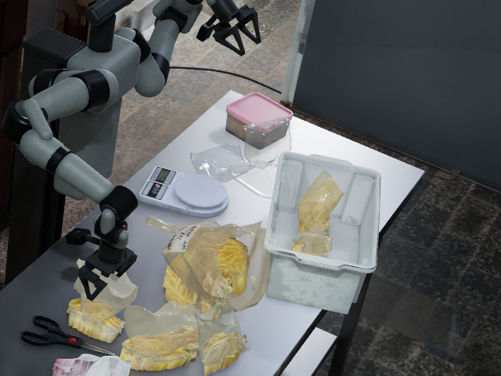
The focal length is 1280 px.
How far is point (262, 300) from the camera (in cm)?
309.0
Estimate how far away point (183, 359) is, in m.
2.84
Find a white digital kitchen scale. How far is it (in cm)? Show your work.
Pixel: (175, 197)
Edges: (145, 183), (228, 203)
Apparent span = √((228 − 145)² + (203 − 183)²) = 85 px
Actual span ≈ 22.6 cm
Distance from the camera = focal length × actual span / apparent span = 1280 × 22.6 / 85 = 340.3 cm
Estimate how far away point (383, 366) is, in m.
4.27
